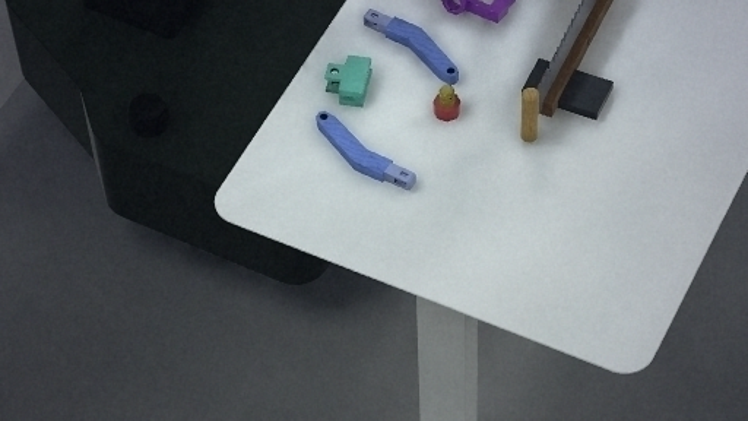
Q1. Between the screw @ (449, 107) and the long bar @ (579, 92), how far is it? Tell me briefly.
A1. ~0.6 ft

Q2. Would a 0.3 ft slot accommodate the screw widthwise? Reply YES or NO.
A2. YES

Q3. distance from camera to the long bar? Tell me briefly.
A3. 9.6 ft or so.

